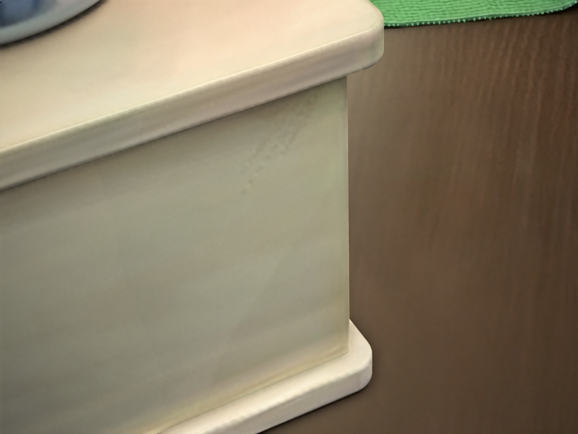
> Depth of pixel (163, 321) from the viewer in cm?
31.6
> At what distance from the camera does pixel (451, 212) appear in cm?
40.9
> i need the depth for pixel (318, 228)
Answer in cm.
32.2
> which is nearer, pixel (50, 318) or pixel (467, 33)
pixel (50, 318)
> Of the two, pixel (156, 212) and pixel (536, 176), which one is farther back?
pixel (536, 176)
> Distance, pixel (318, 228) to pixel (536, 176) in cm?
12.0
